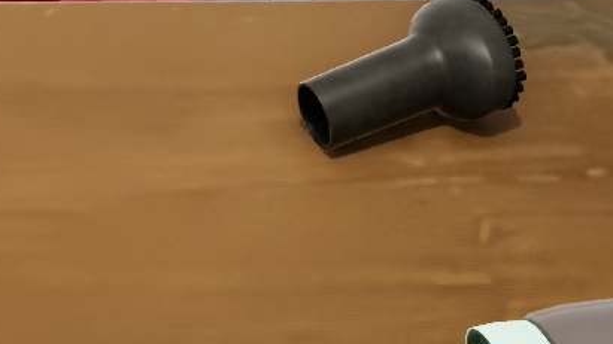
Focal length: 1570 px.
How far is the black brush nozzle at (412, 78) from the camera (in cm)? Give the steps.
True size ~ 10.0 cm
Endpoints: (304, 124), (515, 35)
Apparent size = sqrt((515 - 304)**2 + (124 - 35)**2) = 229 px
Depth = focal length * true size / apparent size = 1570 * 10.0 / 229 = 68.6 cm
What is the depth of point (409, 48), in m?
0.687
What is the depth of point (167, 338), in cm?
59.6
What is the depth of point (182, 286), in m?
0.620
